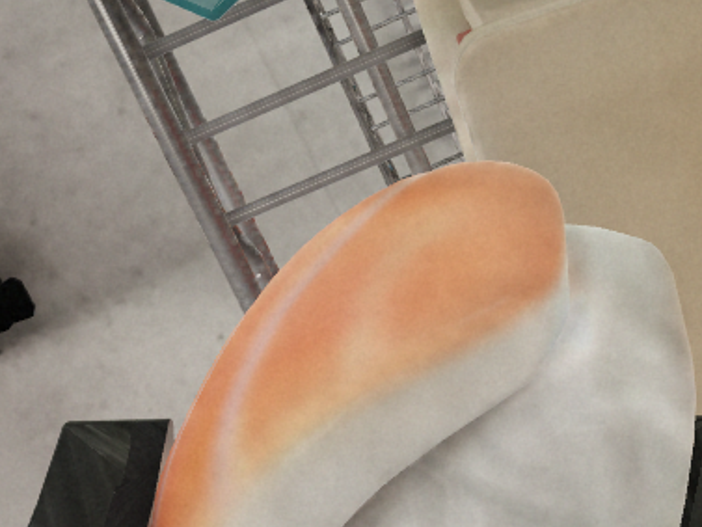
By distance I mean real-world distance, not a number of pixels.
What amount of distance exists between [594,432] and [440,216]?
0.02 meters

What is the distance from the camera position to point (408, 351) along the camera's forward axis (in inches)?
2.73

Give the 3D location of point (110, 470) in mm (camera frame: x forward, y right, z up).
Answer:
(85, -15, -13)

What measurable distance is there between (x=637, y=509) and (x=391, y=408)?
0.048 feet

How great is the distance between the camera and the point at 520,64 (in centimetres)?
17.5

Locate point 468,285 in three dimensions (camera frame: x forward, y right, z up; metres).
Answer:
(0.071, 0.006, -0.001)

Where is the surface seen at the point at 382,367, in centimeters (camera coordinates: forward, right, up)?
(7.0, 0.2, -0.5)

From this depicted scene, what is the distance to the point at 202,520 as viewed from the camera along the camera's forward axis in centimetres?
7.4

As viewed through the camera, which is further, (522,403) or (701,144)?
(701,144)

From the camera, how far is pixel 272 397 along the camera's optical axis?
0.07m

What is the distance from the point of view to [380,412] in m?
0.07

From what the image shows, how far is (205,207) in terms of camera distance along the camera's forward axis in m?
0.29

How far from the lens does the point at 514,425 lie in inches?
2.83

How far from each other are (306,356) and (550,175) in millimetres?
113

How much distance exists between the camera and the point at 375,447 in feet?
0.23

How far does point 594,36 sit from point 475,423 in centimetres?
11.1

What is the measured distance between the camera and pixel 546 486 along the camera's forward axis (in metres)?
0.07

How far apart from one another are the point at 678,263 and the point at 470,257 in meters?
0.12

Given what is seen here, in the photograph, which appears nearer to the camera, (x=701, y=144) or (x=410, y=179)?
(x=410, y=179)
